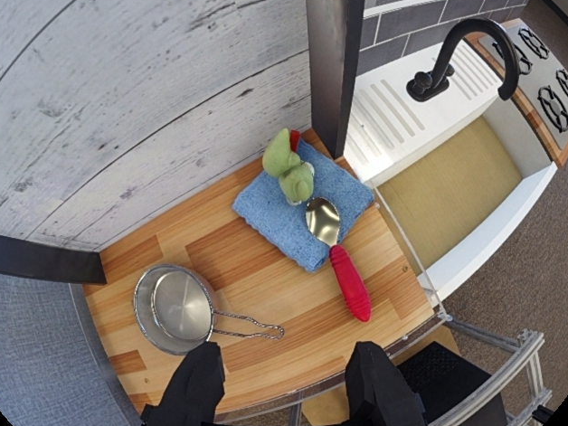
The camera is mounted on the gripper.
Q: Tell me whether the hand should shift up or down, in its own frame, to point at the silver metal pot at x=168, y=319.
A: down
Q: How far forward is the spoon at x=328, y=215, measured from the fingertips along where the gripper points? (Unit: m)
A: 0.151 m
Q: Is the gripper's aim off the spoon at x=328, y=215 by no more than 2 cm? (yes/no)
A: no
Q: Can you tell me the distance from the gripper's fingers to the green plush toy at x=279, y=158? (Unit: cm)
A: 15.1 cm
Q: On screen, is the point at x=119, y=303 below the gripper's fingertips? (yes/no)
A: no
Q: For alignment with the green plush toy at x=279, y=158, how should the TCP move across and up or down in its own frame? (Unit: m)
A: 0.003 m to the left / 0.063 m up
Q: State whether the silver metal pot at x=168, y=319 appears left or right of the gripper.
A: left
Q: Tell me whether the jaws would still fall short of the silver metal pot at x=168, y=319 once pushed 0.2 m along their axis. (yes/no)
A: no
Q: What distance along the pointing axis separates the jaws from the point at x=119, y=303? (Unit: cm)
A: 12.9 cm
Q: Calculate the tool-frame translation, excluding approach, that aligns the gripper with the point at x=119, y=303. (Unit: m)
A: 0.202 m to the left / 0.113 m down
